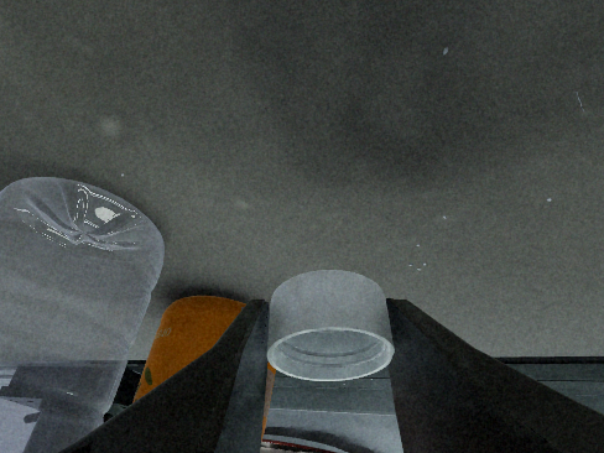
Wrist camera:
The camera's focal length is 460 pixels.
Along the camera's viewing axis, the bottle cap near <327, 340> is 13cm out.
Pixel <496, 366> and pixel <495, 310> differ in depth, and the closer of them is pixel <496, 366>.
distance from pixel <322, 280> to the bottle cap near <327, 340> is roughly 3cm
